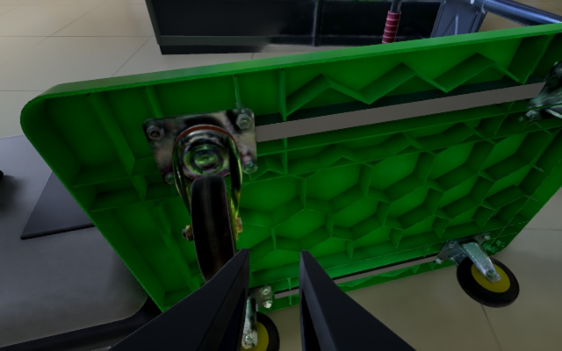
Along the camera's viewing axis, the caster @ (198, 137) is 24.5 cm out.
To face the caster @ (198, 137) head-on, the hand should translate 7.0 cm to the left and 0.8 cm up.
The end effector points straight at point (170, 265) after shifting 16.7 cm to the left and 22.0 cm down.
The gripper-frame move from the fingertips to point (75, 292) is 28.6 cm to the left, 23.1 cm down and 20.1 cm forward.
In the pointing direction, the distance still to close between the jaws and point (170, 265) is 24.5 cm.
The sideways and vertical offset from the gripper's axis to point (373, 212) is 15.0 cm to the right and 16.5 cm down.
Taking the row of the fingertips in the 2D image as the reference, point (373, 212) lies above it.
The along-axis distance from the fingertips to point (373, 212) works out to 30.9 cm.
